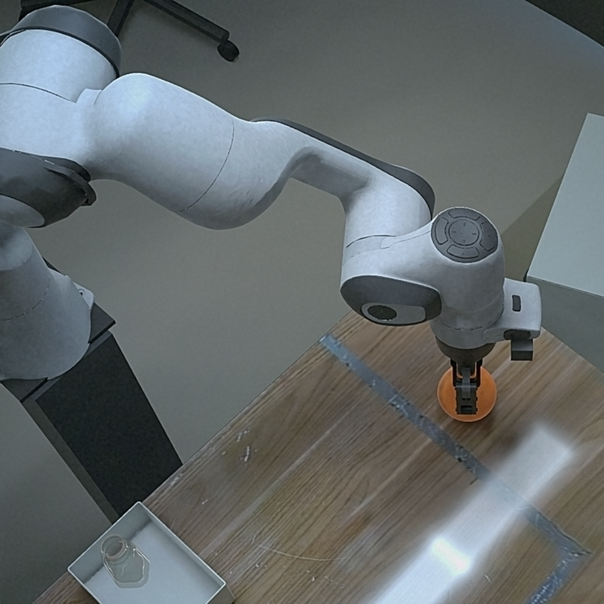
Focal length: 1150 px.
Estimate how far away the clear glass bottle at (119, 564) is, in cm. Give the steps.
Real span ≈ 4.7 cm
Endpoints: (110, 575), (137, 547)
Span in pixels = √((137 - 110)² + (575 - 547)²) = 39 px
Depth = focal length × real span / span in pixels = 1150 × 4.7 / 39 = 138.6 cm
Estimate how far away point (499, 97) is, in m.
2.97
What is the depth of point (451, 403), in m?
1.48
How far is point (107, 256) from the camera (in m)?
2.77
